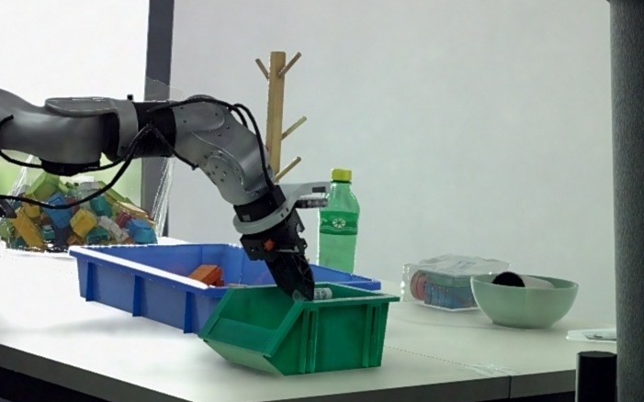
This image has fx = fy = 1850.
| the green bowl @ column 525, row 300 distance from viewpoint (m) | 2.31 |
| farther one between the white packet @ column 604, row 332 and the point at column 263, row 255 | white packet @ column 604, row 332 |
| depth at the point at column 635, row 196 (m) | 1.70 |
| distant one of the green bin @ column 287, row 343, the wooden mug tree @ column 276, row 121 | wooden mug tree |
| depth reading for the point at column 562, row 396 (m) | 2.08 |
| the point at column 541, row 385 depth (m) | 2.03 |
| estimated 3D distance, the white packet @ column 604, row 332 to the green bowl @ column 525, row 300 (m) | 0.11 |
